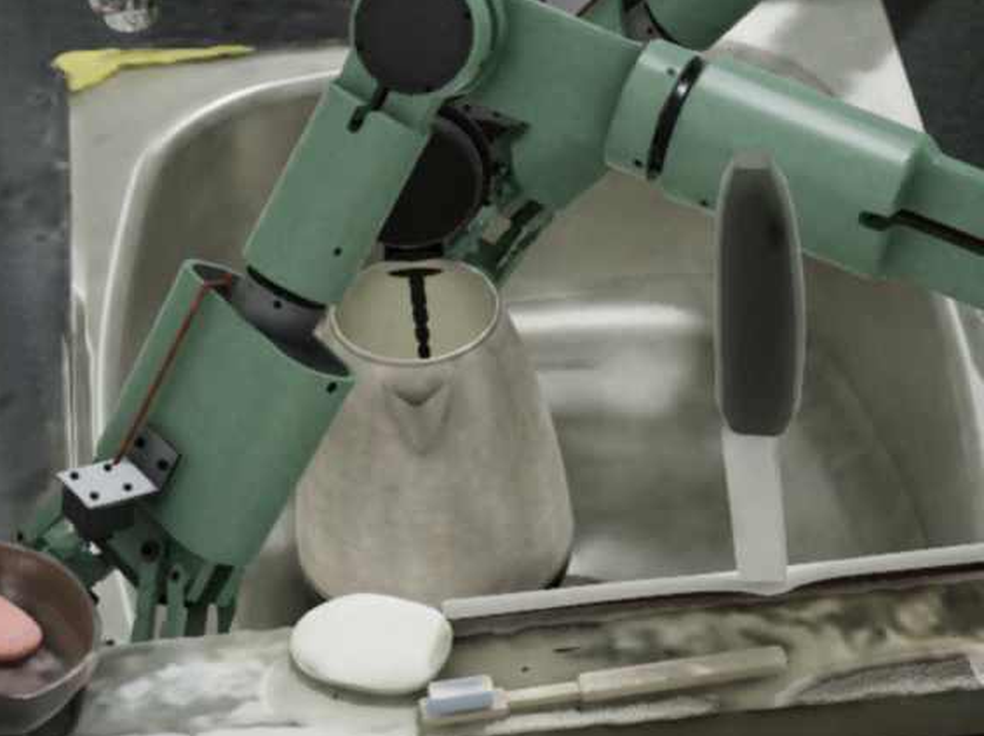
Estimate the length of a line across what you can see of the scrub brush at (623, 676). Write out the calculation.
Real size ≈ 14.4 cm
Endpoints: (418, 706), (785, 653)
Size in the image = √((785 − 418)² + (706 − 653)²) = 371 px
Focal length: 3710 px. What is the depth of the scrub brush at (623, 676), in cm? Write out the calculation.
Distance from the camera = focal length × real size / size in the image = 3710 × 14.4 / 371 = 144.0 cm
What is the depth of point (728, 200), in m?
1.278
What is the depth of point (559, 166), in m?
1.927
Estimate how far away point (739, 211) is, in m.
1.279
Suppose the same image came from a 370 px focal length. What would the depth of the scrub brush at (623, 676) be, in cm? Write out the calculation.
Distance from the camera = focal length × real size / size in the image = 370 × 14.4 / 371 = 14.4 cm
